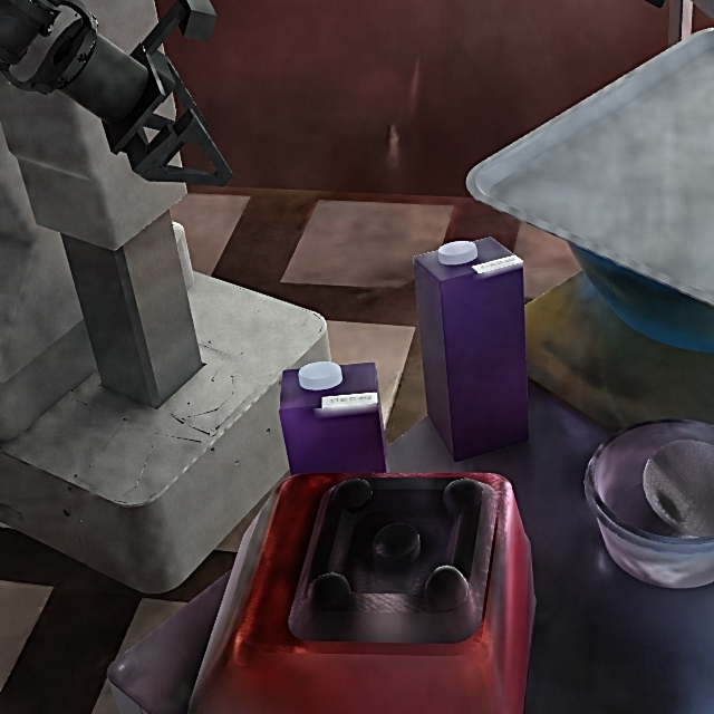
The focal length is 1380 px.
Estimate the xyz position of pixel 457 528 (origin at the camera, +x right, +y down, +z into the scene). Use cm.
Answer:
(6.9, 11.7, 94.2)

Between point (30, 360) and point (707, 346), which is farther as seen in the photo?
point (30, 360)

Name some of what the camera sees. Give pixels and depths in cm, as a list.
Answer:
- purple carton (480,306): 115.9 cm

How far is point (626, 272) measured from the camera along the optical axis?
125.5cm

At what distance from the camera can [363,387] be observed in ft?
3.423

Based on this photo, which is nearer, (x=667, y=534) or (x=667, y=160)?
(x=667, y=534)

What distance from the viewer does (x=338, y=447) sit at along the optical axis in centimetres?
104.6

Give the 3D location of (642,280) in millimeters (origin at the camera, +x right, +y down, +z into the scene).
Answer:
(259, -69, 1249)

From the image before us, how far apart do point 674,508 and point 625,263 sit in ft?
0.708

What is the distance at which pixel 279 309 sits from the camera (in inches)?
89.36

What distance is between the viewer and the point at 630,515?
3.839ft

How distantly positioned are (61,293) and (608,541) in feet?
3.917

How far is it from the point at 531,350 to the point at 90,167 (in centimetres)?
72.1

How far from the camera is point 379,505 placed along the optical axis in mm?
977

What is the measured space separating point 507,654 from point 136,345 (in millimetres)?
1198

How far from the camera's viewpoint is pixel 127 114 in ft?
3.727

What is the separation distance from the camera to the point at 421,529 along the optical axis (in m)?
0.959

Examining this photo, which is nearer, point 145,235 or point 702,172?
point 702,172
